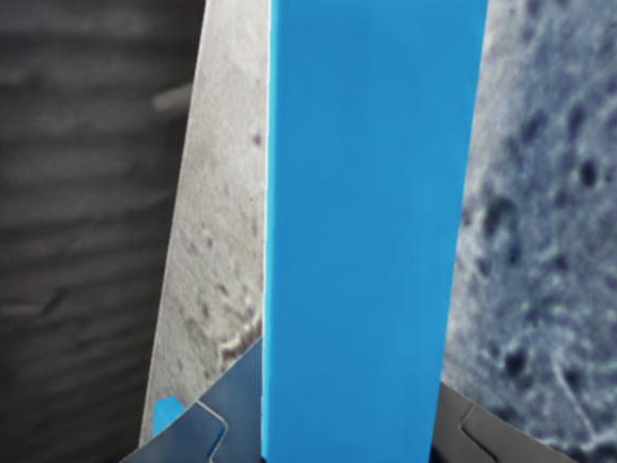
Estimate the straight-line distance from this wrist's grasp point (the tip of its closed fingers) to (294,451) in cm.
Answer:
5.0

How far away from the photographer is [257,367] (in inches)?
3.46

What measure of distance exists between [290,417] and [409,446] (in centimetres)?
1.2

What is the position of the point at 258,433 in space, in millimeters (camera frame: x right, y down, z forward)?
(-5, 22, 67)

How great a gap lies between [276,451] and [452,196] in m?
0.030

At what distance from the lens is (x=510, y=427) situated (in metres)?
0.071

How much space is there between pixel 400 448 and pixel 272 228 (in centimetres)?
2.6

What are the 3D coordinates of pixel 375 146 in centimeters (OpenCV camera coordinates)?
(0.6, -0.7, 5.1)

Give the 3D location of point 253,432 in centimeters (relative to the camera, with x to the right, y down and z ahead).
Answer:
(-0.6, 2.2, 6.7)

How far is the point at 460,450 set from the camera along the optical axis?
0.065m

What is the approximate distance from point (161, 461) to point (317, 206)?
0.030m

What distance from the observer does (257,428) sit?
0.068m

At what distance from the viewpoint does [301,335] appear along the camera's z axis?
0.057 metres

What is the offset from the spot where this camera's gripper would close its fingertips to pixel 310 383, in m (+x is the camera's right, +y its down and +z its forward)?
(0.000, -0.009, -0.053)

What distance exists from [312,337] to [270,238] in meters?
0.010

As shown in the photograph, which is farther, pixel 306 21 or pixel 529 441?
pixel 529 441

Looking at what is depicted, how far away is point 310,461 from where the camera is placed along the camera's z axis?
6.2 centimetres

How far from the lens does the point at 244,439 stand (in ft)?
0.214

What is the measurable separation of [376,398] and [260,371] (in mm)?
30

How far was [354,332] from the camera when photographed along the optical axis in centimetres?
5.7

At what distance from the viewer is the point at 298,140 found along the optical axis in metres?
0.051
